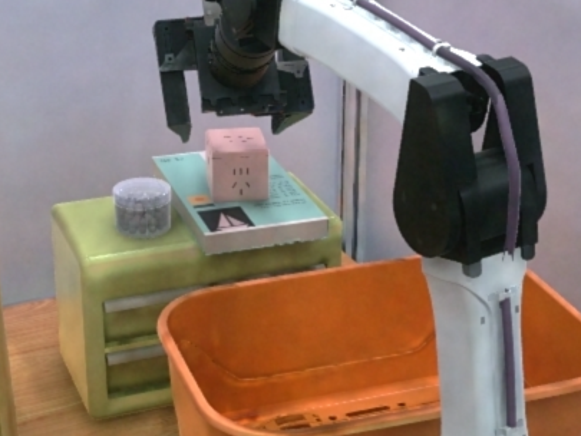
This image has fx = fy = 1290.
If I'm looking through this camera, how far away is the surface at (494, 181)?
=> 0.89 m
Checking: how far is the surface at (248, 78) from the small pink box at (238, 178)?
=> 0.20 m
What's the distance to the small pink box at (238, 178) from the camera position?
=> 1.33 m
Of the two, the surface at (248, 78) and the surface at (402, 336), which is closest to the camera?
=> the surface at (248, 78)
If I'm looking through this camera, how far away is the surface at (403, 373)?
=> 1.36 m
what is distance of the surface at (159, 367) to the camera
=> 1.36 m
How far from the camera would you say the surface at (289, 356) is?
=> 1.31 m
